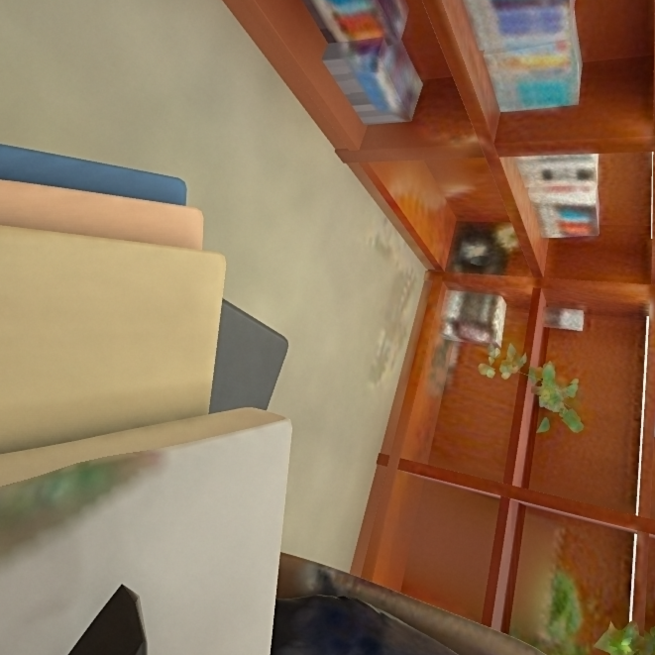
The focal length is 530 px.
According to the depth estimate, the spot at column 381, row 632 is 71.7 centimeters from the camera.
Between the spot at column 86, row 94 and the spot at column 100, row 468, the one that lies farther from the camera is the spot at column 86, row 94.
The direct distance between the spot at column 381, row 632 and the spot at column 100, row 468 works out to 68.1 centimeters.
